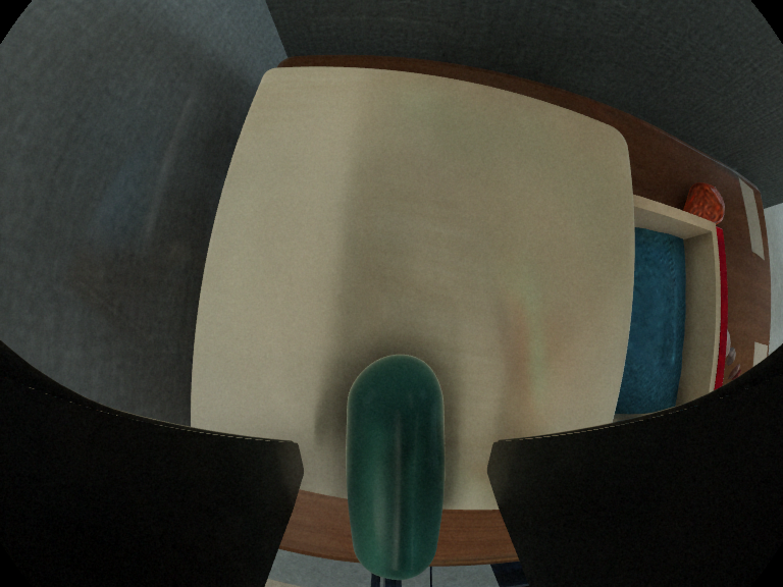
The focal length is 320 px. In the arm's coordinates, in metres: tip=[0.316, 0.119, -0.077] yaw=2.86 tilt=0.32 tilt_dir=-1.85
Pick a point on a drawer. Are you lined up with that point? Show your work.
Drawer: at (705, 355)
Spot straight below the gripper: (395, 444)
Offset right in the image ≈ 0.167 m
Offset up in the image ≈ 0.013 m
Image right, in the arm's axes = (cos(yaw), sin(yaw)) = (cos(2.86), sin(2.86)) = (-0.961, 0.278)
Image up, in the arm's axes = (-sin(yaw), cos(yaw)) = (-0.278, -0.961)
Move = offset right × image right + offset up × image up = 0.167 × (-0.961, 0.278) + 0.013 × (-0.278, -0.961) = (-0.164, 0.034) m
Target = tip + move = (0.316, 0.119) + (-0.164, 0.034) = (0.152, 0.153) m
Length of the move = √((-0.164)² + 0.034²) = 0.167 m
Lined up (within 0.02 m)? 0.167 ≥ 0.02, so no
